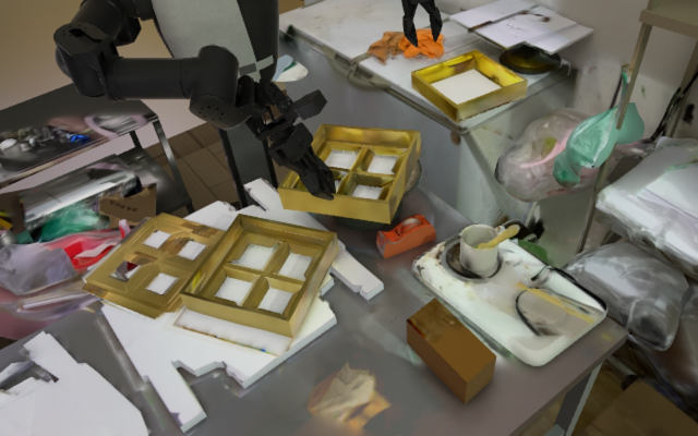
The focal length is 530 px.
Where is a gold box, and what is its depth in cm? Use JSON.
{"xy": [476, 80], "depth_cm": 178.3}
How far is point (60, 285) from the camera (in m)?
1.553
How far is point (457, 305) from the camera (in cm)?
111.7
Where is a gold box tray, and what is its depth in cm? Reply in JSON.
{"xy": [356, 209], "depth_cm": 113.5}
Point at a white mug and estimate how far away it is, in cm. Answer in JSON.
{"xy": [468, 258], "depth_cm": 114.1}
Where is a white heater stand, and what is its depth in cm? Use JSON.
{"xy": [575, 311], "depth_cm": 106.8}
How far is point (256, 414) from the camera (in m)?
1.000
